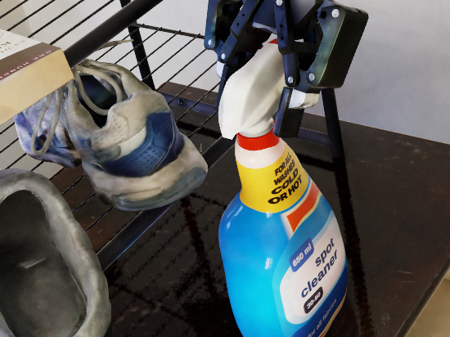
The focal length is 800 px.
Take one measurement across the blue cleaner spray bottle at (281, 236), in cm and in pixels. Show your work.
Actual span ≈ 10.8 cm
Edge pixels: (218, 236), (340, 236)
Span in the image = 340 - 218 = 122 px
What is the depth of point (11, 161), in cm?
188.4
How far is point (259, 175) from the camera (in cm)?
61.0
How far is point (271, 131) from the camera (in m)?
0.60
